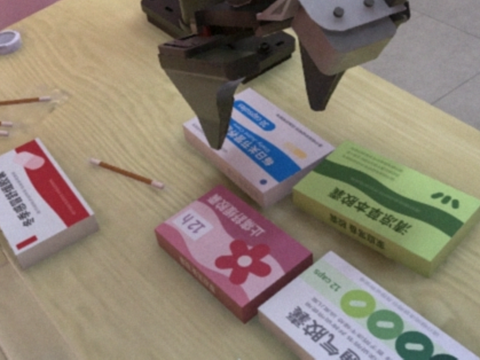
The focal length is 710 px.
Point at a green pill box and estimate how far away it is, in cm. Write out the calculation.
Pixel: (359, 185)
Endpoints: (317, 165), (460, 242)
Size in pixels = √((460 - 317)² + (242 - 165)²) = 162 px
True size ≈ 12.3 cm
Depth = focal length × true size / size in pixels = 710 × 12.3 / 162 = 53.9 cm
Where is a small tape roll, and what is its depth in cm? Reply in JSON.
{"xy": [5, 47], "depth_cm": 82.0}
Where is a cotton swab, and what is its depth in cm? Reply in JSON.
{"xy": [88, 158], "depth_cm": 65.8}
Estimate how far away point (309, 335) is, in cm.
46.6
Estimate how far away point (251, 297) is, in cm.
49.1
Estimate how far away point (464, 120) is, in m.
1.694
